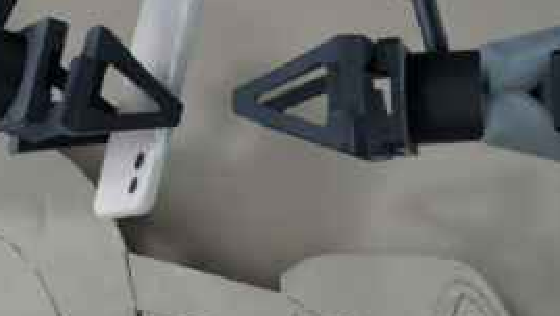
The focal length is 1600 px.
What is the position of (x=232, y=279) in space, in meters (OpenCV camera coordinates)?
(-0.034, 0.086, 1.132)

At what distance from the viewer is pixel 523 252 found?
46.41 inches

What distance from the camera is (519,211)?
1200mm

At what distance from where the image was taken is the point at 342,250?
1.16m

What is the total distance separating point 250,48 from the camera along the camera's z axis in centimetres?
125.7

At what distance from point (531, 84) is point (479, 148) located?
0.26 meters

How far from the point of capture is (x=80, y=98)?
0.94 metres

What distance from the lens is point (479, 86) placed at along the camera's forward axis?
952 mm

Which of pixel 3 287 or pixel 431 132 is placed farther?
pixel 3 287

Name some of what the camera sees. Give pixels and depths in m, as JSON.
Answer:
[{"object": "phone", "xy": [159, 42], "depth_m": 1.030}]

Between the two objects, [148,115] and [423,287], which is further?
[423,287]

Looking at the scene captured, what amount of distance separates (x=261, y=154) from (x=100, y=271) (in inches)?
6.84

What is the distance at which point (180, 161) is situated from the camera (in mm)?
1185

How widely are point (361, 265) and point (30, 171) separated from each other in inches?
9.52

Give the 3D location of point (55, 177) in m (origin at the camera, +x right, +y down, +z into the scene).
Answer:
(-0.159, 0.014, 1.127)

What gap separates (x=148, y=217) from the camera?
1153mm

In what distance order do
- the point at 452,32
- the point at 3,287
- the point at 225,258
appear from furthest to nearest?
1. the point at 452,32
2. the point at 225,258
3. the point at 3,287

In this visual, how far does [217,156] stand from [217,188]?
0.03 metres
